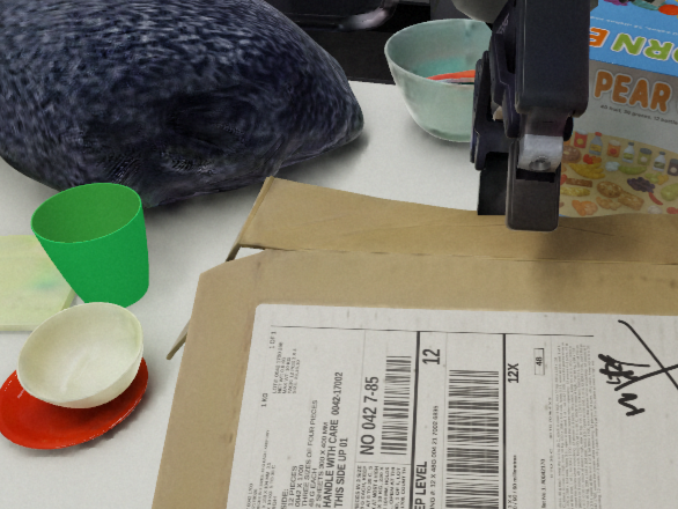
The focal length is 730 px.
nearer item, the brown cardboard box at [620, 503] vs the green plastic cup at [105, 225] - The brown cardboard box
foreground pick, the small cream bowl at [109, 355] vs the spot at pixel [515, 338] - The spot at pixel [515, 338]
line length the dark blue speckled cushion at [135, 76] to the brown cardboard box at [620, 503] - 475 millimeters
